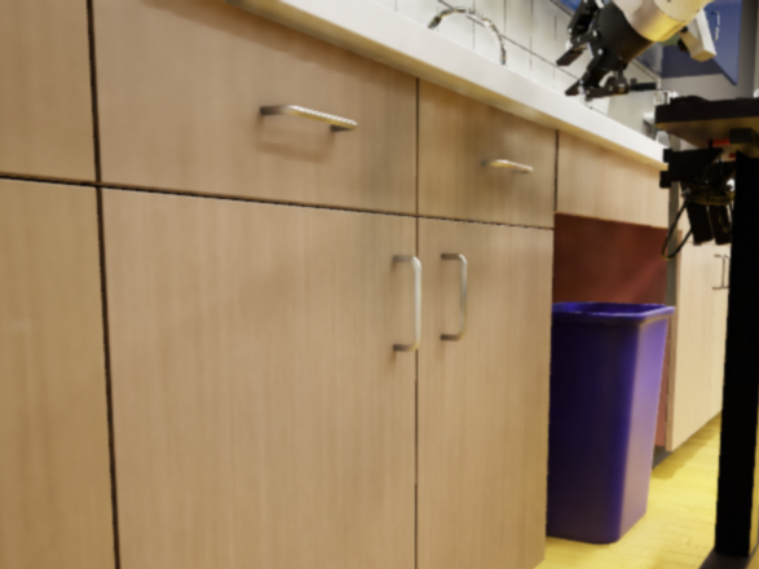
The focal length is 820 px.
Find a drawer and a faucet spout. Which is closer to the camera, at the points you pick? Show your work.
Drawer: at (495, 175), depth ≈ 114.7 cm
Faucet spout: at (479, 17), depth ≈ 196.3 cm
Compare the depths: 114.7 < 196.3
Closer to the camera: drawer
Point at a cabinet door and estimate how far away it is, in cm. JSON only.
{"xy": [687, 317], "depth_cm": 229.2}
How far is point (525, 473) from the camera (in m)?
1.33
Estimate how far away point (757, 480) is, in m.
1.43
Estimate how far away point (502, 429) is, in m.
1.23
